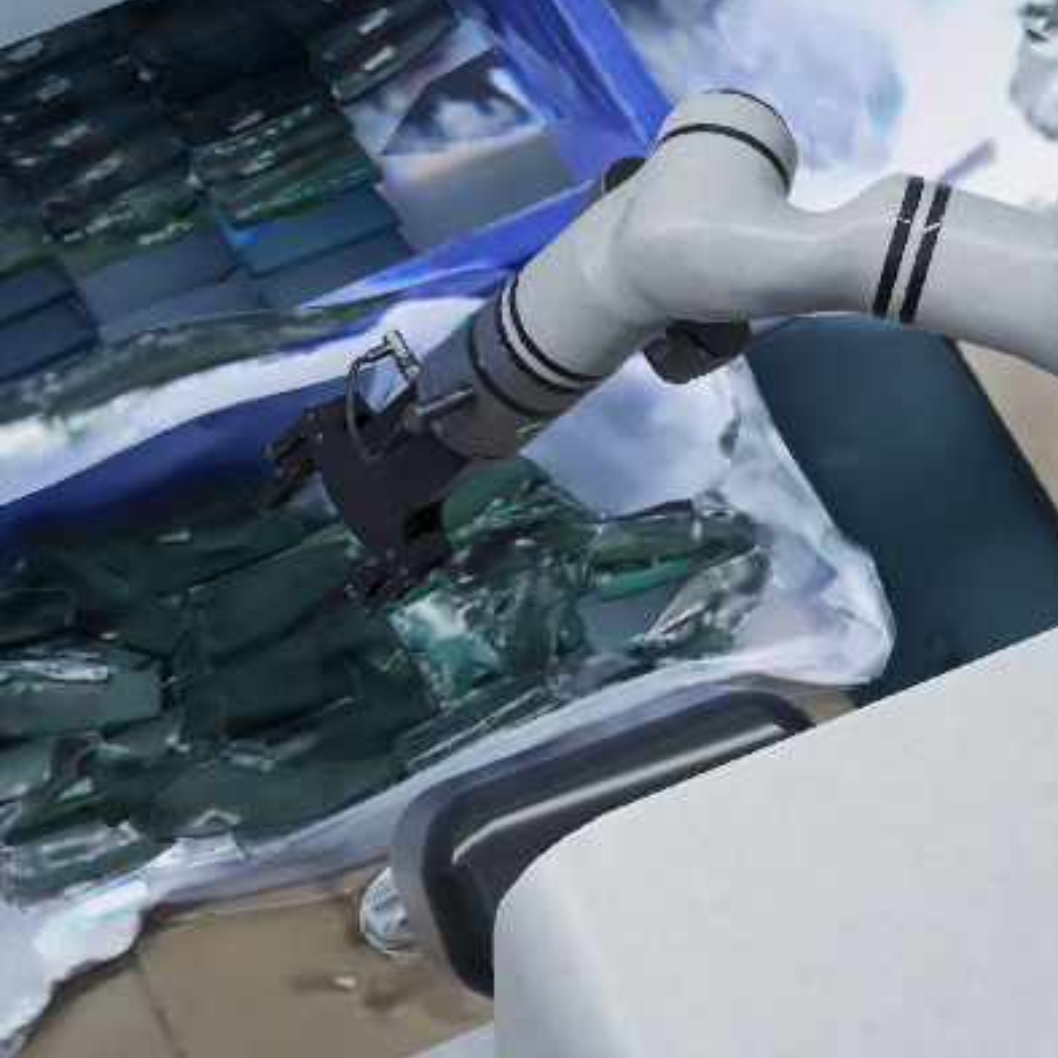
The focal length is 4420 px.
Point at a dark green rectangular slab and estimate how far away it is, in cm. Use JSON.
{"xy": [264, 586], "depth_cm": 207.6}
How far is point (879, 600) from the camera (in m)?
2.108
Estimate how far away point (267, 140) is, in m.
2.219
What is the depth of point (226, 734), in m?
2.048
